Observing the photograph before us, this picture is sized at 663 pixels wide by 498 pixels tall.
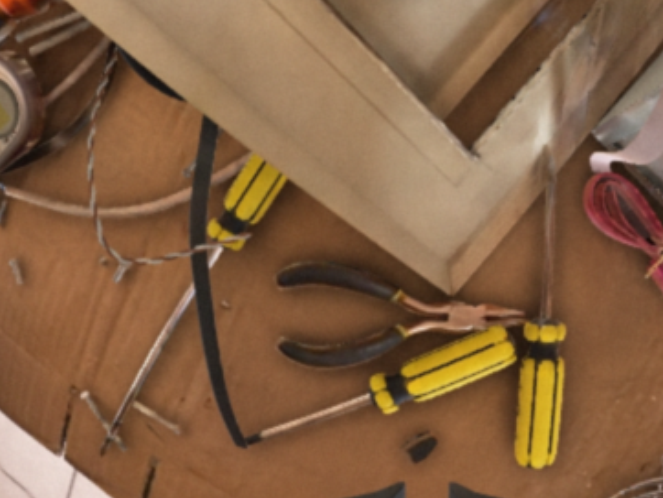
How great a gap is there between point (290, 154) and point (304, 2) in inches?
2.08

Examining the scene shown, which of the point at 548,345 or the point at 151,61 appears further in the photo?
the point at 548,345

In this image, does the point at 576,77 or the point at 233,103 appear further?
the point at 576,77

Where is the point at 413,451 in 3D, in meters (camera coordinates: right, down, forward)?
(0.037, 0.101, 0.258)

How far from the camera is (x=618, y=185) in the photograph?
0.227 meters

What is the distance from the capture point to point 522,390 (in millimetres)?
237

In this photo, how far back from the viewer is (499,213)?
0.808ft

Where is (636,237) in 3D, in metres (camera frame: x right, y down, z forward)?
(0.142, -0.003, 0.227)

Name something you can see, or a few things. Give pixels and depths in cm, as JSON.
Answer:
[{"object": "yellow screwdriver", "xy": [469, 357], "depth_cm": 23.6}]

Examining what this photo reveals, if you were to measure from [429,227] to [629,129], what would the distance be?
0.098 m

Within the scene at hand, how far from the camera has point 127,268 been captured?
282 mm

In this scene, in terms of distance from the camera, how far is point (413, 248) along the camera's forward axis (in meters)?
0.234

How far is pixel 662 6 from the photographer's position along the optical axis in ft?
0.739

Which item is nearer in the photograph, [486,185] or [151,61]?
[151,61]

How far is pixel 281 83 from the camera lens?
0.178 metres

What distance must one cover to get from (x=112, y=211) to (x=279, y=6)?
15.9cm

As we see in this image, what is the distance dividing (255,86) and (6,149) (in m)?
0.194

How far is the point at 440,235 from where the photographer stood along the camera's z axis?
0.790ft
